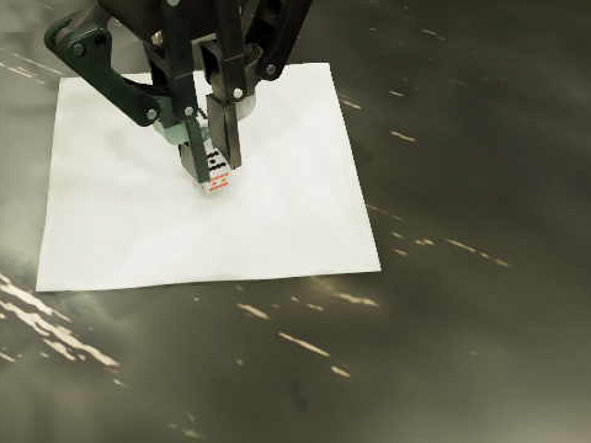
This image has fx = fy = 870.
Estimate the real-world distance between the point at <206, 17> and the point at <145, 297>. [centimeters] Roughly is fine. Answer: About 13 centimetres.
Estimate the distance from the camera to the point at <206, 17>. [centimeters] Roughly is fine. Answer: About 39 centimetres.
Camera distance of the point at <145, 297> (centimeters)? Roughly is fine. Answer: About 41 centimetres.
